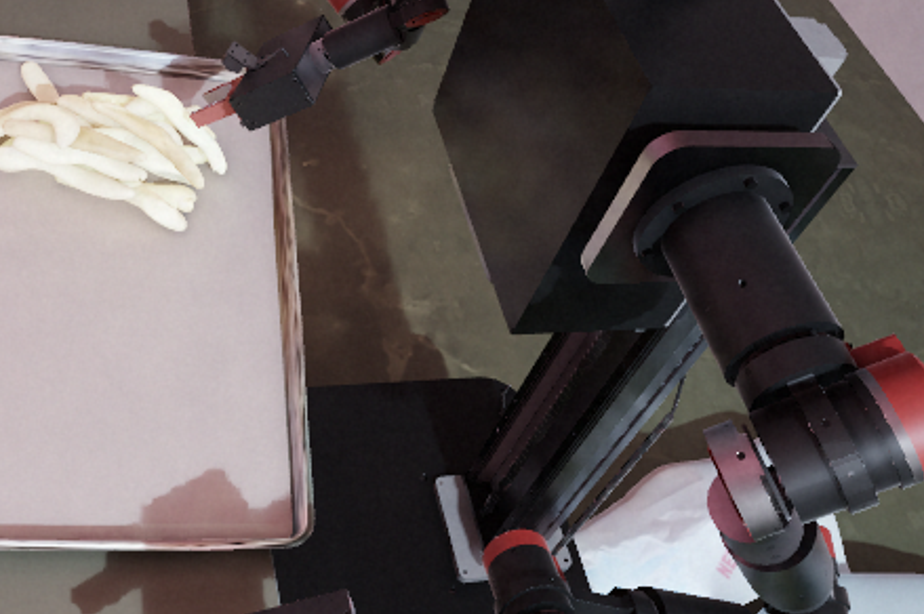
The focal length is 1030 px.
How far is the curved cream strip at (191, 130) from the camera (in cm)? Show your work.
True size ≈ 13.6 cm
Edges: (143, 84), (225, 163)
Size in the image = √((225 − 143)² + (163 − 84)²) = 114 px
Depth = focal length × true size ÷ size in the image = 1030 × 13.6 ÷ 114 = 122.9 cm
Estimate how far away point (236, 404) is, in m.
1.071
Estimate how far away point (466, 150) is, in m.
1.009
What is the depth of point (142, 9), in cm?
146.4
